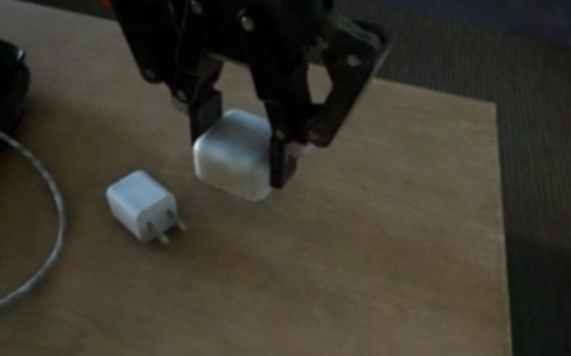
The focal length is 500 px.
(1) The small white charger seen at column 149, row 218 is how far from the white charging cable seen at column 61, row 239?
A: 0.090 m
B: 0.051 m
Solution: B: 0.051 m
(2) What's the depth of the white charging cable seen at column 61, row 239 in this frame?
A: 0.168 m
B: 0.291 m
Solution: B: 0.291 m
(3) From this vantage point, how far off is the surface at column 280, row 335?
A: 0.118 m
B: 0.256 m
Solution: B: 0.256 m
(4) Can you tell me which is farther away, the small white charger seen at column 149, row 218 or the surface at column 42, row 113?
A: the small white charger seen at column 149, row 218
B: the surface at column 42, row 113
Solution: B: the surface at column 42, row 113
(5) Identify whichever of the surface at column 235, row 14 and the surface at column 549, row 301 lies farther from the camera.
A: the surface at column 549, row 301
B: the surface at column 235, row 14
Solution: A: the surface at column 549, row 301
(6) What's the depth to the surface at column 93, row 54?
A: 0.425 m
B: 0.869 m
Solution: A: 0.425 m
(7) How far off is the surface at column 68, row 218 from whoever took this picture?
A: 0.304 m
B: 0.089 m
C: 0.563 m
D: 0.164 m
Solution: A: 0.304 m
